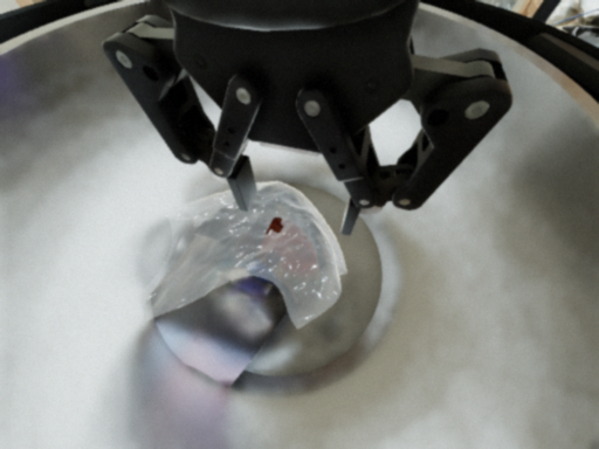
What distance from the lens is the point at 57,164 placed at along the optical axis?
110 mm

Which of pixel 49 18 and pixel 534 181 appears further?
pixel 49 18

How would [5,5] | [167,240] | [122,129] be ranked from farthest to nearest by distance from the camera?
1. [5,5]
2. [167,240]
3. [122,129]

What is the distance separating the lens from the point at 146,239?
173 mm

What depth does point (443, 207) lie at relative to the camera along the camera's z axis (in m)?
0.136

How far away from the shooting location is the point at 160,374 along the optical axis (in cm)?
11.4

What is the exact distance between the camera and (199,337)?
152 millimetres

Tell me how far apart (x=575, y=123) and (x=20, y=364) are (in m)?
0.186

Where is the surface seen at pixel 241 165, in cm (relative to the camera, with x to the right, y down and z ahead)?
(-3.7, -3.7, 13.9)

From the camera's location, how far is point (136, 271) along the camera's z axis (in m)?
0.156

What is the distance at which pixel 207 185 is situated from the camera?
8.82 inches

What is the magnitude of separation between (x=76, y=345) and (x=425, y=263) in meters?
0.186

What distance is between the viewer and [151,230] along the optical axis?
178mm

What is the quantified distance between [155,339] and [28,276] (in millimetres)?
77

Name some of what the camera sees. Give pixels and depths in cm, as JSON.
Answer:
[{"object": "clear plastic bag", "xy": [198, 290], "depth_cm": 15.5}]

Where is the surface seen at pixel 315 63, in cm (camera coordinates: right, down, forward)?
(0.5, -5.1, 7.0)

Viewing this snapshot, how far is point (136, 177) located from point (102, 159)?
25 mm

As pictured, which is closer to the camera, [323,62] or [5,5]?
[323,62]
